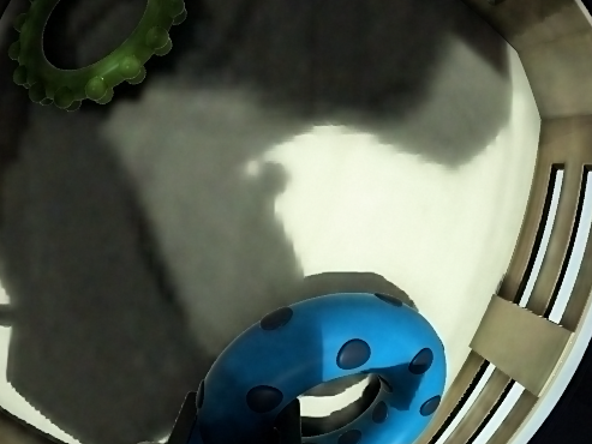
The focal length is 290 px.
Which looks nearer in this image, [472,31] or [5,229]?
[5,229]

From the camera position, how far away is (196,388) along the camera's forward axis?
0.310 feet

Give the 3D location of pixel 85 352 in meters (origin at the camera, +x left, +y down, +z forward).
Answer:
(0.080, 0.051, 0.083)

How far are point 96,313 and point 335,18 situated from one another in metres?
0.14

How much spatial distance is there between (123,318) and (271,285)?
0.06m

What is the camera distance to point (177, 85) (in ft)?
0.25

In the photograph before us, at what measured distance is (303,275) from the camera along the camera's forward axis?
3.77 inches

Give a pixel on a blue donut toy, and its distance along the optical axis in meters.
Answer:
[241, 393], 0.068 meters

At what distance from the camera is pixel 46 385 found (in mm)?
80

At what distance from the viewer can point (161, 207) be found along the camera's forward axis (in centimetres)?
8.2

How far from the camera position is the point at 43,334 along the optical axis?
7.7cm

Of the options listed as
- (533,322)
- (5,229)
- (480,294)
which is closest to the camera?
(5,229)

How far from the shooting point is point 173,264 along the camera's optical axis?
0.09m

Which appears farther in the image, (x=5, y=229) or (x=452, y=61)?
(x=452, y=61)

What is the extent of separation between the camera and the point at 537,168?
115 millimetres

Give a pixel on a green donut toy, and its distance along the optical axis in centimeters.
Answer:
(149, 37), 6.2 centimeters

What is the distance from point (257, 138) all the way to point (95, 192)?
0.06 metres

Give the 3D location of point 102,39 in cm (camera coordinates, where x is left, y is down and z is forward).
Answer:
(6.5, -6.2, 6.8)
